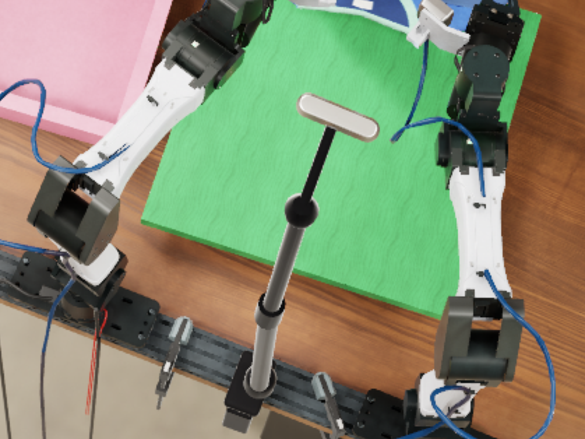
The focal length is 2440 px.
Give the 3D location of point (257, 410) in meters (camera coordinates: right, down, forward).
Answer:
(-0.047, 0.255, 3.273)

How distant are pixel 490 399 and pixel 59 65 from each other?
763 mm

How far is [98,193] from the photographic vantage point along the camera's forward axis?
286.4 centimetres

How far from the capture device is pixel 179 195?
3.315m

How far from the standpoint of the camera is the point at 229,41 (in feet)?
9.704

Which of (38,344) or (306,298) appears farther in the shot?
(38,344)

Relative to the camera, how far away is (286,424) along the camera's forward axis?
12.831ft

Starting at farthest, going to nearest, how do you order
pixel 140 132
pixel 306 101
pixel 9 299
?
1. pixel 9 299
2. pixel 140 132
3. pixel 306 101

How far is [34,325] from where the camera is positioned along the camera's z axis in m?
4.080

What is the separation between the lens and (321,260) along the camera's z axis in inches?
130.12

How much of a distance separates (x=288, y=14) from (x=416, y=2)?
0.595 feet

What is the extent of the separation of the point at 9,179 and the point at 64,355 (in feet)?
2.448

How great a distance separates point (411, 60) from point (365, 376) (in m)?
0.449

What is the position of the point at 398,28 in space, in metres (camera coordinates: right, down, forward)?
(0.149, -0.267, 3.424)

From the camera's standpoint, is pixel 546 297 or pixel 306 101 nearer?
pixel 306 101

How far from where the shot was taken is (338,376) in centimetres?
333.2

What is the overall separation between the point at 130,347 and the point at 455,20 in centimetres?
64.8

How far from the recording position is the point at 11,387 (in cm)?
404.1

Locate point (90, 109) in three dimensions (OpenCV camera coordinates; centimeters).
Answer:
(-28.3, -15.3, 341.7)

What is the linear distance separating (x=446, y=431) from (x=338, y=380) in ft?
0.634

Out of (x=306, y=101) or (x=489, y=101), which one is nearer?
(x=306, y=101)

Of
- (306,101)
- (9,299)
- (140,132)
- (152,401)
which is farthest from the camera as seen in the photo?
(152,401)

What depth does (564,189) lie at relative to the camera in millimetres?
3456
